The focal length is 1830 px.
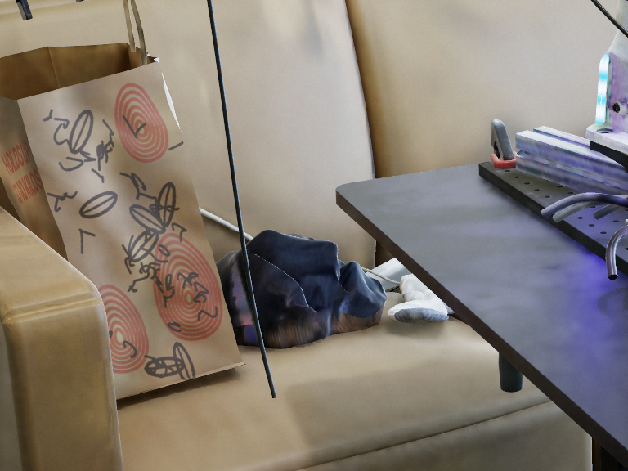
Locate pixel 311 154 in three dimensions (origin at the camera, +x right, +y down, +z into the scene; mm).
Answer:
(-3, -110, 2499)

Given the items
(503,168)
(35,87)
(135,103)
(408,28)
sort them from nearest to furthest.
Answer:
(503,168) → (135,103) → (35,87) → (408,28)

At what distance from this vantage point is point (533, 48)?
263.3 cm

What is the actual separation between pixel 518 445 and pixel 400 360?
6.94 inches

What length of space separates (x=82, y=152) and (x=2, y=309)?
294 millimetres

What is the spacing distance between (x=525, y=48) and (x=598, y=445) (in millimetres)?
684

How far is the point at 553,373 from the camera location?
1446 mm

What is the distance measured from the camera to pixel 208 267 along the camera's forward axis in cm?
210.8

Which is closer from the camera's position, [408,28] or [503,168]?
[503,168]

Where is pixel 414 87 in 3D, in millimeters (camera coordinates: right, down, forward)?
(141, -207, 2558)

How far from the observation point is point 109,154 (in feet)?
6.757

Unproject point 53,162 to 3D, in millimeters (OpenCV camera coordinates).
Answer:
(-290, -81, 2038)

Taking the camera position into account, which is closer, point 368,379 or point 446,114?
point 368,379

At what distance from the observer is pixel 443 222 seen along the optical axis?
5.968 feet

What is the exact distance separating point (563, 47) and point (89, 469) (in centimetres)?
111.0

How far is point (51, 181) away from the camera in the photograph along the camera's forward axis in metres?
2.040

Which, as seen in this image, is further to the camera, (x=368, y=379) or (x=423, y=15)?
(x=423, y=15)

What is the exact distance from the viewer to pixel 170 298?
6.900ft

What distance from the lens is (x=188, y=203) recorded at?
2.094 metres

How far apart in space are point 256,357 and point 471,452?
0.965 ft

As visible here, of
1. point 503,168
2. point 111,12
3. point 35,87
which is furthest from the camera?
point 111,12

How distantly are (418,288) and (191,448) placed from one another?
21.87 inches

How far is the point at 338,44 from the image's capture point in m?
2.536
